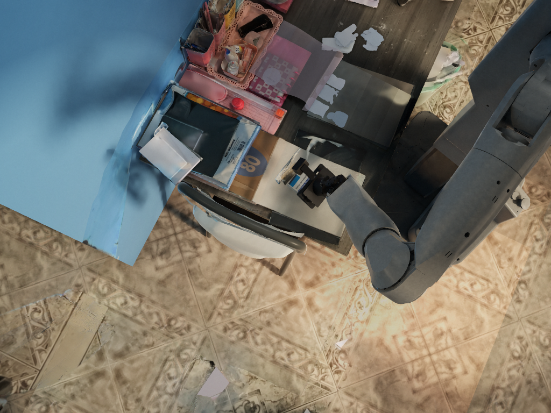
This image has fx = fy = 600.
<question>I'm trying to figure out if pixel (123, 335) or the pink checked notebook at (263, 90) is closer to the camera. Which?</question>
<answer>the pink checked notebook at (263, 90)</answer>
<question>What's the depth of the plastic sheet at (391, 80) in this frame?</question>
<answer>6.5 ft</answer>
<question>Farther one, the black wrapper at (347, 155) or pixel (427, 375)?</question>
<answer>pixel (427, 375)</answer>
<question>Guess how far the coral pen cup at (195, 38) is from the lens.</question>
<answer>6.3 ft</answer>
